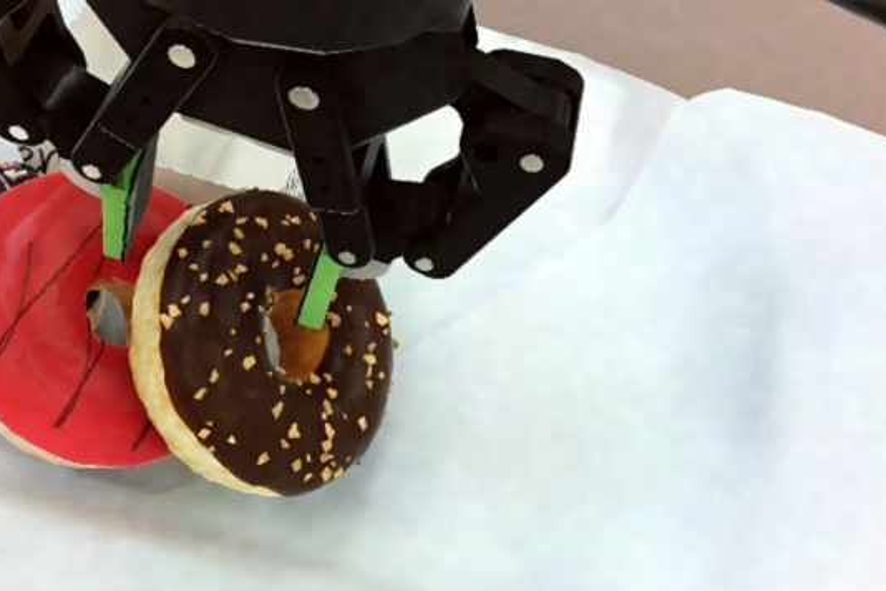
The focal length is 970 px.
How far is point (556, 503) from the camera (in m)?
0.335
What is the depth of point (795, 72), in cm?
54.5
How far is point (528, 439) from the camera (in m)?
0.353
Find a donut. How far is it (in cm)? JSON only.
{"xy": [236, 424], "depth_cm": 27.1}
